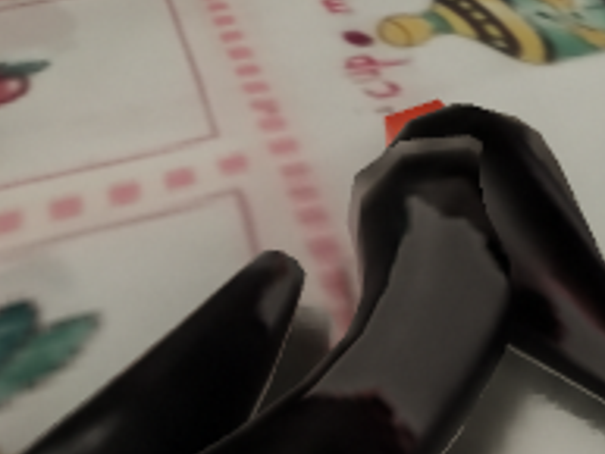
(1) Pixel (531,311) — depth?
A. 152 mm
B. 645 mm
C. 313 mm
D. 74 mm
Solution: D
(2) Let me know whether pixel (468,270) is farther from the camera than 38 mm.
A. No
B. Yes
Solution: B
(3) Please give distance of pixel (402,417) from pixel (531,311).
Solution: 19 mm
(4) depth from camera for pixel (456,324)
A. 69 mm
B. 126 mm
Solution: A
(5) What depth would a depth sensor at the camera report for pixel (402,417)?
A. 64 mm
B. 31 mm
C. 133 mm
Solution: A
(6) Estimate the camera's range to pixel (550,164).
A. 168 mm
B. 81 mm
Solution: B
